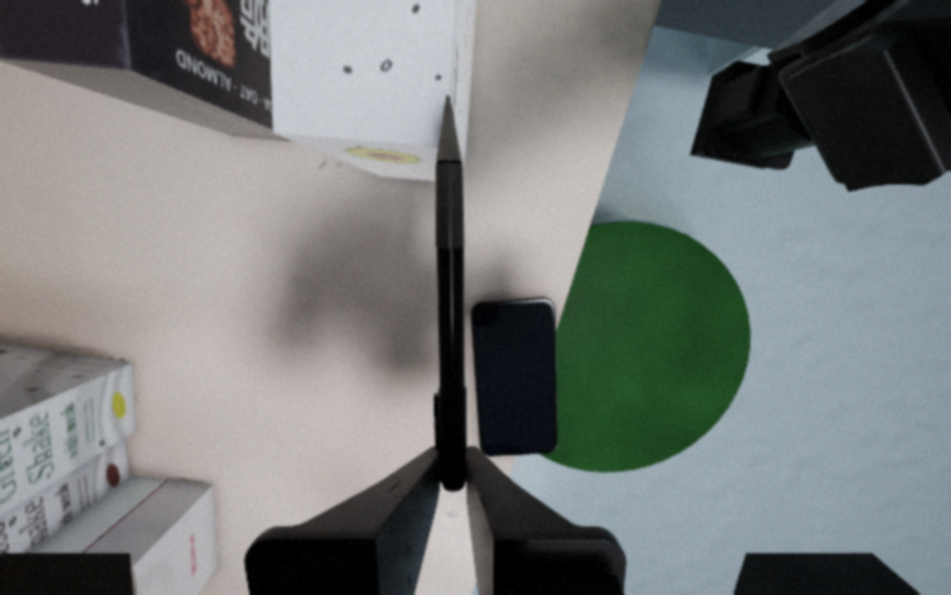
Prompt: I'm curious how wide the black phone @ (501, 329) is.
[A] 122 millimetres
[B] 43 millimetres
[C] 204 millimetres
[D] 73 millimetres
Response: [D]

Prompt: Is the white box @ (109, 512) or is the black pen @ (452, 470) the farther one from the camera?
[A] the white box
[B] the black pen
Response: [A]

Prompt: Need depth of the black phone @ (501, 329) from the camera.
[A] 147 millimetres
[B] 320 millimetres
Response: [B]

